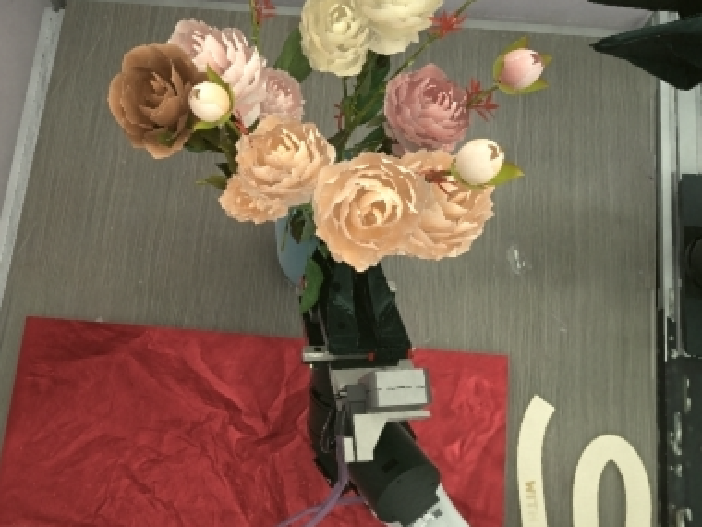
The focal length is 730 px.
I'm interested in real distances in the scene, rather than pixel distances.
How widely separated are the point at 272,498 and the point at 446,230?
0.44 meters

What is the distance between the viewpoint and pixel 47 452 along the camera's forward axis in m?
0.75

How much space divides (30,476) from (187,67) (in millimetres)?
532

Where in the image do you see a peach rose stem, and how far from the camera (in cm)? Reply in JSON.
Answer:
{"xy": [363, 206], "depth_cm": 37.4}

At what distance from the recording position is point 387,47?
1.551 feet

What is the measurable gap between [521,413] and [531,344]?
0.07 metres

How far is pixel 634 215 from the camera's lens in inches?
32.30

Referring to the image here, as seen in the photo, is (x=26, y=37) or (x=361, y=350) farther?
(x=26, y=37)

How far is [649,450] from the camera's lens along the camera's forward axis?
0.76m

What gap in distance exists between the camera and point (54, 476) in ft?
2.44

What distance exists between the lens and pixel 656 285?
0.81m

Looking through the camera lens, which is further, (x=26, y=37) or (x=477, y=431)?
(x=26, y=37)

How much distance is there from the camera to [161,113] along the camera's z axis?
39.8cm

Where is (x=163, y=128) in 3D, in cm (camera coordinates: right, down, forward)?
(-10.9, -7.8, 42.1)

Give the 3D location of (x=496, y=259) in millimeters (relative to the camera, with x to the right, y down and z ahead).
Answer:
(159, -4, 806)

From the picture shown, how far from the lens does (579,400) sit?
770mm

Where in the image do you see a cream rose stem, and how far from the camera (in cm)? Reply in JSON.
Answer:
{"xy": [337, 32], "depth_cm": 46.1}

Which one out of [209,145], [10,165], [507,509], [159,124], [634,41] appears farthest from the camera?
[10,165]

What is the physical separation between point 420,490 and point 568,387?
296 millimetres
